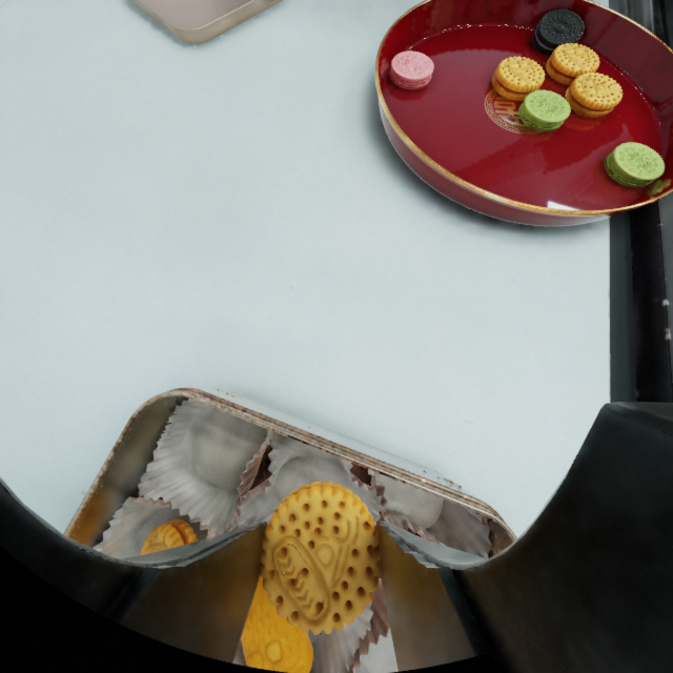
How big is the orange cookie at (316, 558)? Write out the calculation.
Real span ≈ 4.6 cm
Endpoints: (259, 558), (380, 558)
Apparent span = 380 − 259 = 121 px
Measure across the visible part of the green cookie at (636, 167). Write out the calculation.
Real span ≈ 4.3 cm
Endpoints: (616, 147), (651, 181)
Apparent span = √((651 − 616)² + (181 − 147)²) = 49 px
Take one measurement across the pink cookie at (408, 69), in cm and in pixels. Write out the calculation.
Real span ≈ 4.2 cm
Endpoints: (391, 66), (432, 74)
Apparent span = √((432 − 391)² + (74 − 66)²) = 42 px
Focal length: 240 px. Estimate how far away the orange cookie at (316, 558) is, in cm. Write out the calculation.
Depth = focal length × real span ÷ apparent span = 240 × 4.6 ÷ 121 = 9.1 cm
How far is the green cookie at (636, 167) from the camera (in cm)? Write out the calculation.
Depth = focal length × real span ÷ apparent span = 240 × 4.3 ÷ 49 = 21.1 cm
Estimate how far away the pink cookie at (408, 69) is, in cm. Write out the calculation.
Depth = focal length × real span ÷ apparent span = 240 × 4.2 ÷ 42 = 24.0 cm
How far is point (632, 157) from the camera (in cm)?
21.8
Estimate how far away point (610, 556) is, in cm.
1.9
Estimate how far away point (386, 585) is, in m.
0.084
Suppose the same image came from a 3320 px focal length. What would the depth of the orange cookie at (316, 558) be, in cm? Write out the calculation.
Depth = focal length × real span ÷ apparent span = 3320 × 4.6 ÷ 121 = 126.2 cm
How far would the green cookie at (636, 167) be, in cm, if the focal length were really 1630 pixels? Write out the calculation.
Depth = focal length × real span ÷ apparent span = 1630 × 4.3 ÷ 49 = 143.0 cm
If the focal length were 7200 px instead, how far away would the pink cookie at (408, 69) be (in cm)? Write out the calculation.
Depth = focal length × real span ÷ apparent span = 7200 × 4.2 ÷ 42 = 720.0 cm
